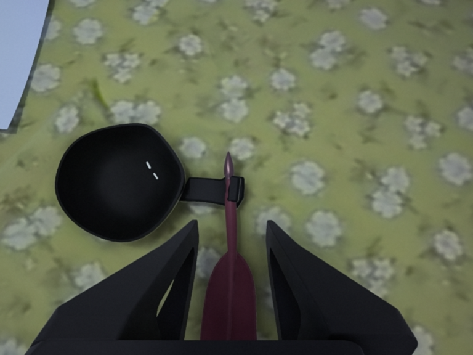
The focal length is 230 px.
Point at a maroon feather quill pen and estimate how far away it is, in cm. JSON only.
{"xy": [238, 293], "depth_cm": 13.6}
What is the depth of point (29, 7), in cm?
18.1
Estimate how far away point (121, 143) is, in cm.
15.3
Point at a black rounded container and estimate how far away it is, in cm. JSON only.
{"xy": [106, 177], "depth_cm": 15.3}
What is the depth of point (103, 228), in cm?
13.8
